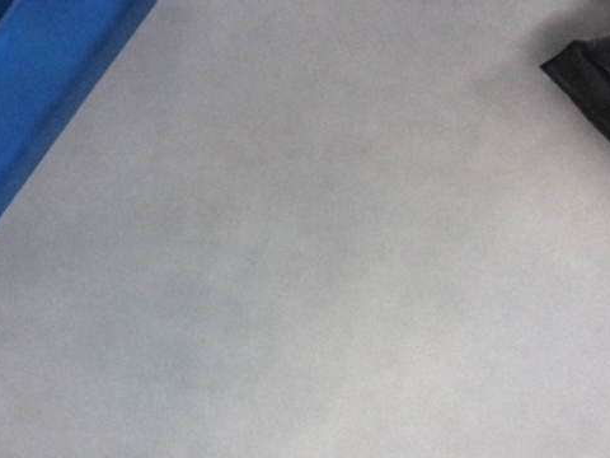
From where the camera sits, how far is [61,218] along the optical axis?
0.196m

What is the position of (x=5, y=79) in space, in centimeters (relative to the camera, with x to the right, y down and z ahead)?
(-3.7, -1.8, 11.6)

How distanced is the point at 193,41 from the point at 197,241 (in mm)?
42

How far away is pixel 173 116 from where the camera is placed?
196mm

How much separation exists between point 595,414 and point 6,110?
0.154 meters

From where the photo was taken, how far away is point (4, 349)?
198 mm

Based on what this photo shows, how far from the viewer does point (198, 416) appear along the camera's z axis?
0.671ft

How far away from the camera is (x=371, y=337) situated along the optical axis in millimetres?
207

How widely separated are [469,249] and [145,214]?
0.071 meters

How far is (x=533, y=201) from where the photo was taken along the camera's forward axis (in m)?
0.207

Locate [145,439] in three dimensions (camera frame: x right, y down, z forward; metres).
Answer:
(-0.034, 0.046, 0.204)

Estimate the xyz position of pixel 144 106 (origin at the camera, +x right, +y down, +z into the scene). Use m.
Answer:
(-0.033, -0.025, 0.195)

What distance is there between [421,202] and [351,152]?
0.063 ft

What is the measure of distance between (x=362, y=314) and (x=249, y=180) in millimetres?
39

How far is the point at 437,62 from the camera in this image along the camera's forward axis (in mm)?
201

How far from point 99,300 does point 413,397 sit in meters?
0.072

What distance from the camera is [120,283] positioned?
19.9cm

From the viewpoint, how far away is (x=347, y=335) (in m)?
0.206
